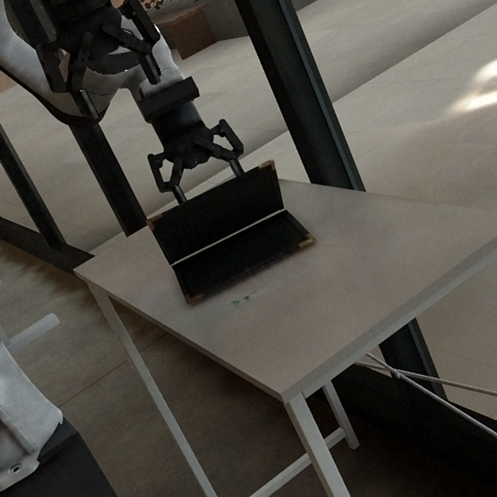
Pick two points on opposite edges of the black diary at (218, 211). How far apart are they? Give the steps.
Actual size ≈ 21.3 cm
Endpoints: (158, 242), (278, 182)
Size in pixels = √((278 - 158)² + (242 - 182)²) = 134 px
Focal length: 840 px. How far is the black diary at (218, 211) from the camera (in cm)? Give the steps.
Distance from the camera = focal length · actual size / size in pixels = 840 · 21.3 / 134 = 133.5 cm
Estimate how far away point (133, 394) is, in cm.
270.6
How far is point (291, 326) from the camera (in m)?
1.06
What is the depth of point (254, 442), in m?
2.20
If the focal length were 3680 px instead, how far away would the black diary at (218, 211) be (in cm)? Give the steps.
Distance from the camera = focal length · actual size / size in pixels = 3680 · 21.3 / 134 = 585.0 cm
